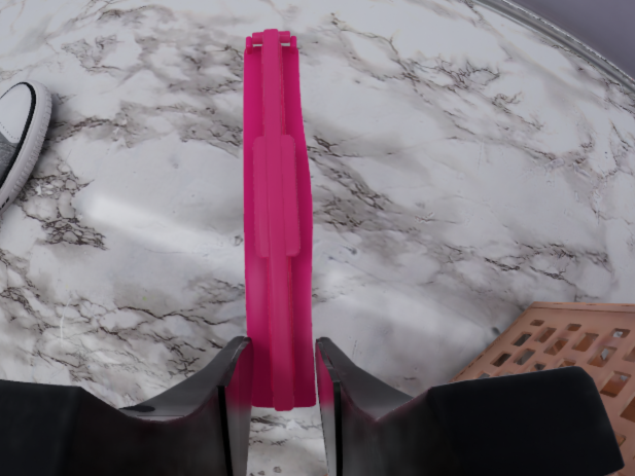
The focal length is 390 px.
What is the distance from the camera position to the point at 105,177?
0.27m

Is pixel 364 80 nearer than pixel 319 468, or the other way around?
pixel 319 468

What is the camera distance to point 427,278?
261mm

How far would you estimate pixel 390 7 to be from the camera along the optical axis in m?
0.29

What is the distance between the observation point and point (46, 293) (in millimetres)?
254

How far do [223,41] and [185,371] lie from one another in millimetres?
262

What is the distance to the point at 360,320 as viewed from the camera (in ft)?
0.84

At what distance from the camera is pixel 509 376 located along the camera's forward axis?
3.4cm

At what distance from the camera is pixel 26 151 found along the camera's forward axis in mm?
246

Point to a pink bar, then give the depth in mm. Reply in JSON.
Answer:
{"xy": [267, 87], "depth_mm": 150}

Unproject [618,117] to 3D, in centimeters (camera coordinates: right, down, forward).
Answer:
(29.3, -12.5, 28.7)

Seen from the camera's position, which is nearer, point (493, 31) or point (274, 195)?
point (274, 195)

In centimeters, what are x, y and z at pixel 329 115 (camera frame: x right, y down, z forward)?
(1.0, -9.1, 27.8)

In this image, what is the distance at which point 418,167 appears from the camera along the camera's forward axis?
0.27 metres

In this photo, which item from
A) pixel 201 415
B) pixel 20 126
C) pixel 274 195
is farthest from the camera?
pixel 20 126

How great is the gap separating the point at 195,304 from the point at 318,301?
0.281ft

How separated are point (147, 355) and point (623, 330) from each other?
0.30 m

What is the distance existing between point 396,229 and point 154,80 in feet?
0.74
